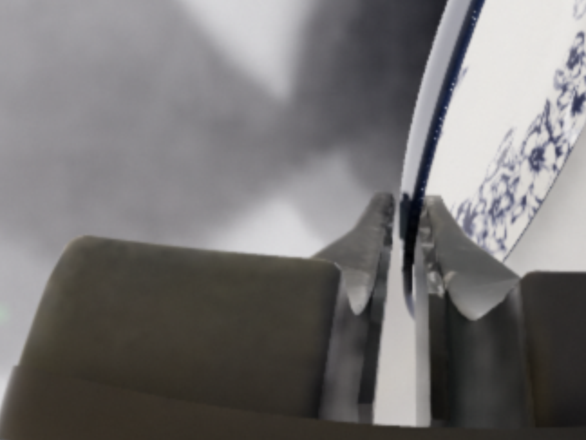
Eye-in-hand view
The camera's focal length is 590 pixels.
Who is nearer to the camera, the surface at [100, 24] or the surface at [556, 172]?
the surface at [100, 24]
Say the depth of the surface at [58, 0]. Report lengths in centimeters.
7.8 centimetres
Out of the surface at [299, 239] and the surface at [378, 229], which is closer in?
the surface at [378, 229]
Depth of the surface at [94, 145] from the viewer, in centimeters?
10.1 centimetres
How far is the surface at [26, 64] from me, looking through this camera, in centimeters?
8.1 centimetres
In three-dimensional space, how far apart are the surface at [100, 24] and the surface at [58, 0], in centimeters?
0.9 centimetres
